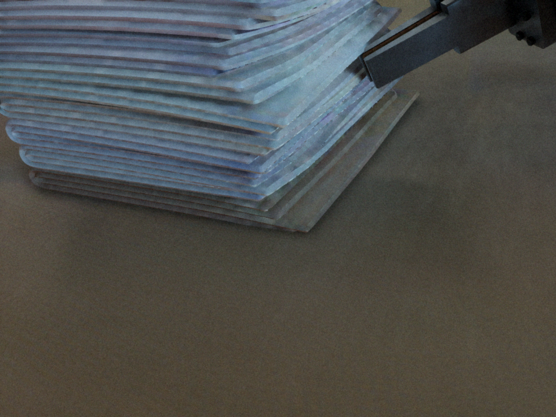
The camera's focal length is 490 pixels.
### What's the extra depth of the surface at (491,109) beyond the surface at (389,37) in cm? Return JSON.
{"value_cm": 6.4}

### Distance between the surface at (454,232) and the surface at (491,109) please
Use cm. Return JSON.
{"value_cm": 12.2}

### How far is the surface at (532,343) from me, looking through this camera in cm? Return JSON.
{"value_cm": 15.4}

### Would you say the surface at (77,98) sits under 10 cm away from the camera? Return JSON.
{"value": false}

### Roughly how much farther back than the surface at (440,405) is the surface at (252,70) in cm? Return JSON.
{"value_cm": 3.5}

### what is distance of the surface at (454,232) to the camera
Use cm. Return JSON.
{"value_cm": 20.0}

